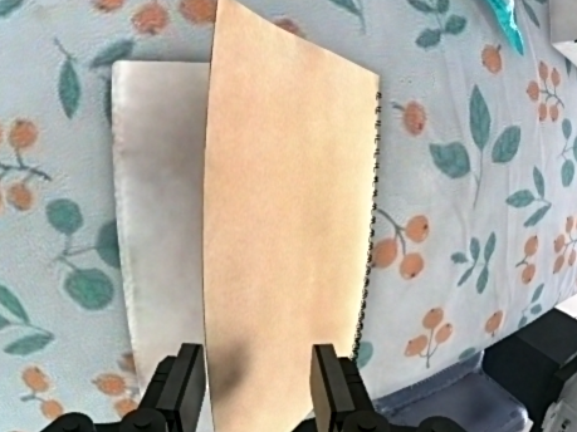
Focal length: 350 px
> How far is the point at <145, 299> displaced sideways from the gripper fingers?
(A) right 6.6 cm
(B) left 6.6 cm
B
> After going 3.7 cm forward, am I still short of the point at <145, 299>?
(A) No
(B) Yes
B
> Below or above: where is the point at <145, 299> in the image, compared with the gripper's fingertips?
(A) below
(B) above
B
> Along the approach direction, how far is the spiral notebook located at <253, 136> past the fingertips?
0.9 cm
